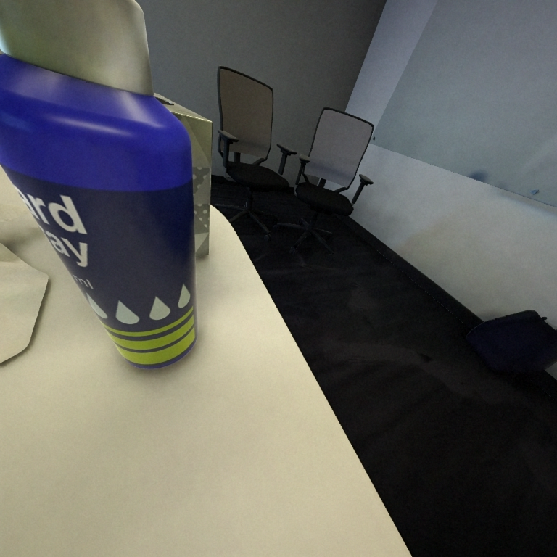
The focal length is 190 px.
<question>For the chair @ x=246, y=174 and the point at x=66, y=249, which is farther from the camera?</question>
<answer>chair @ x=246, y=174</answer>
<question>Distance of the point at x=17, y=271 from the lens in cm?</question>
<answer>14.7</answer>
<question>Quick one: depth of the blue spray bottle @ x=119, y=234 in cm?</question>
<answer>6.0</answer>
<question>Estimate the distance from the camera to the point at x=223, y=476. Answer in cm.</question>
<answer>10.1</answer>
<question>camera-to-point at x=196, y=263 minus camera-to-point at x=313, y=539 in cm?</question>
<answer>12.1</answer>
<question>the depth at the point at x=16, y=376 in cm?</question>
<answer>10.8</answer>
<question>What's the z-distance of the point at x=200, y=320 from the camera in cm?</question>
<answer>16.4</answer>
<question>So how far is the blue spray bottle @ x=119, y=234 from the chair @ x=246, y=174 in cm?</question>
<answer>155.3</answer>
